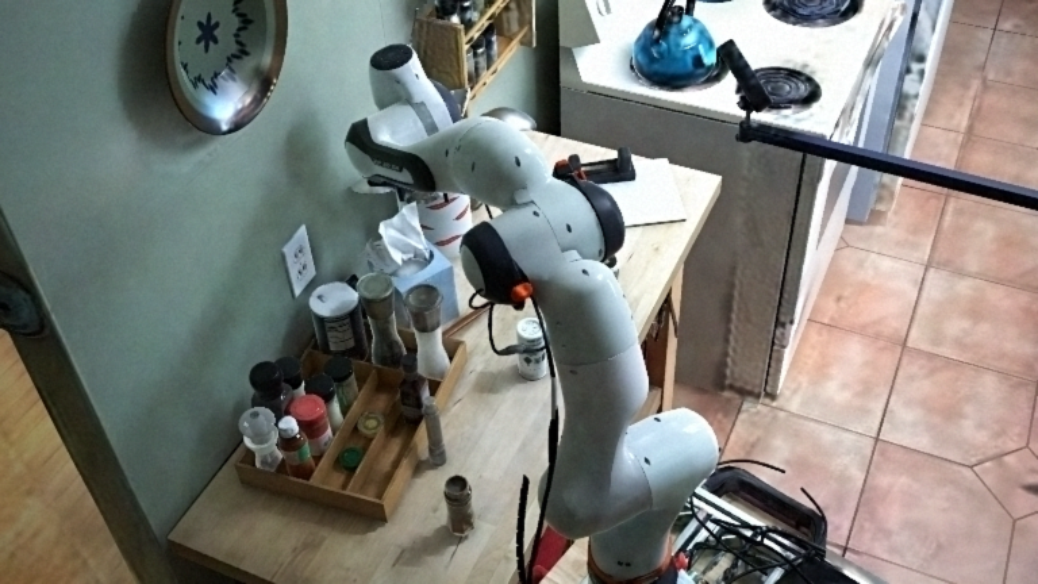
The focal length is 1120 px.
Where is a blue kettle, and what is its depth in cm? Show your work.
Location: (657, 50)
Edge pixels: (634, 43), (714, 43)
Size in the image = 714 - 634 = 80 px
Real size ≈ 18.4 cm
Distance from the camera = focal length × real size / size in the image = 1120 × 18.4 / 80 = 257.6 cm
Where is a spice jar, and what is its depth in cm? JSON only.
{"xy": [456, 495], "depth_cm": 166.3}
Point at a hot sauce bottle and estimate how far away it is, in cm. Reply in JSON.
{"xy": [296, 469], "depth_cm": 177.2}
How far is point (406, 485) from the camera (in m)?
1.81
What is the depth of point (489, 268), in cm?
137.3
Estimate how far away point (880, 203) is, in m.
3.49
